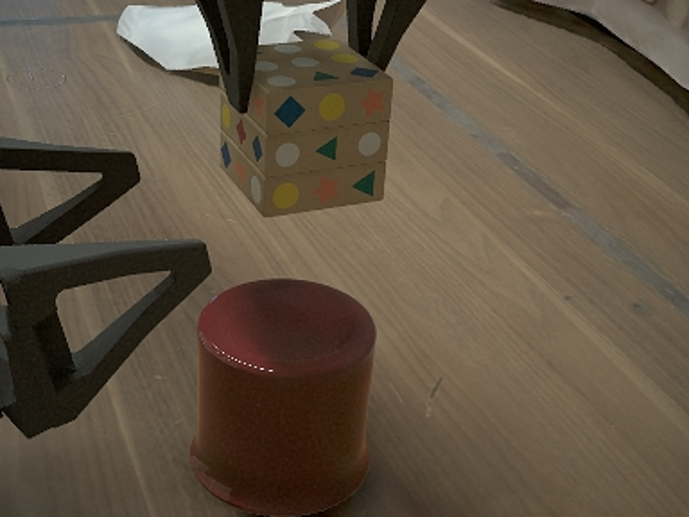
So which is further, the surface at (447,331) or the surface at (372,478)?
Answer:
surface at (447,331)
Estimate the distance between the camera and the cube seen at (275,158). Use inches. A rough figure will do. Digits only.
Answer:
18
Checking: how far is the red cup seen at (296,394) from my camera right now in inches? A rough figure will do. Digits only.
Answer:
19
distance from camera to the surface at (521,332) in inches? A rough figure will do. Digits only.
Answer:
26
